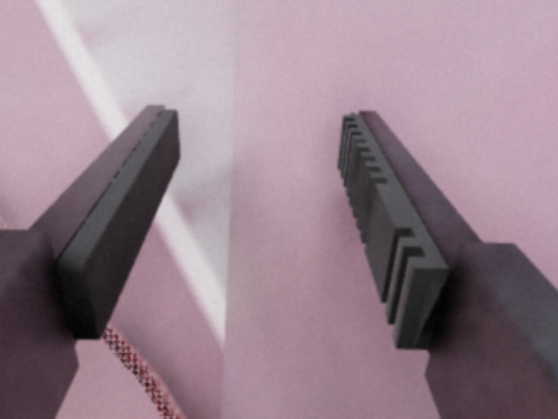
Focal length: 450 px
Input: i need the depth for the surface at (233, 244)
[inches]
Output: about 4.2 inches
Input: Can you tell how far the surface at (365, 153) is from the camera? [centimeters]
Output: about 7.6 centimeters
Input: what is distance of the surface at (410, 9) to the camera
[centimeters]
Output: about 12.2 centimeters
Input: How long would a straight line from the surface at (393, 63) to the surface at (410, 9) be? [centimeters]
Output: about 1.8 centimeters
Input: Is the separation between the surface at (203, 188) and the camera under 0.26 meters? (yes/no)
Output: yes
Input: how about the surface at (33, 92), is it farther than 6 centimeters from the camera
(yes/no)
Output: yes
